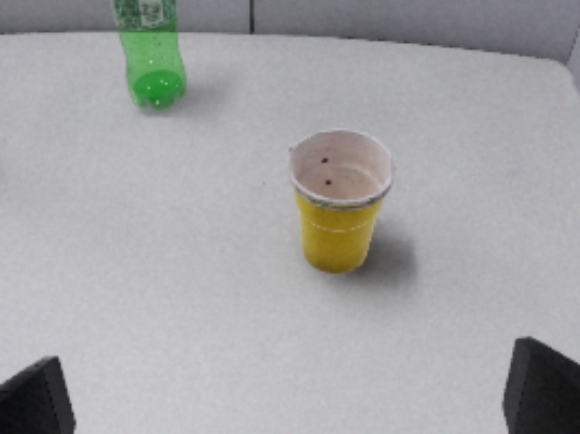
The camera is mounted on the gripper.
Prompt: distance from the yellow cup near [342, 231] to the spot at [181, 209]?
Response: 0.157 m

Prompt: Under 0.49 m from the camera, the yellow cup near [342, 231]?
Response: Yep

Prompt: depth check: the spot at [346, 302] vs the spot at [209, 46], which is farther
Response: The spot at [209, 46]

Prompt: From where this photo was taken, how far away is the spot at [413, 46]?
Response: 0.647 m

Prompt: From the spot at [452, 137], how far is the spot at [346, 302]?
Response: 0.222 m

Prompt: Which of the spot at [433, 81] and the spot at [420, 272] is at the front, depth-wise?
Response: The spot at [420, 272]

